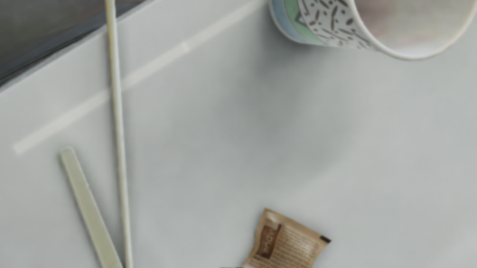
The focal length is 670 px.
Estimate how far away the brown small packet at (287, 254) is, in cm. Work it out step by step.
Physical size ≈ 4.7 cm
Opposite edges: (254, 239), (312, 266)
Apparent size = √((312 - 254)² + (266 - 239)²) = 64 px
Distance from the camera = focal length · physical size / apparent size = 670 · 4.7 / 64 = 49.2 cm
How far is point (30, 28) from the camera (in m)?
1.232
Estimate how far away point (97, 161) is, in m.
0.426
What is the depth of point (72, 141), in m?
0.418
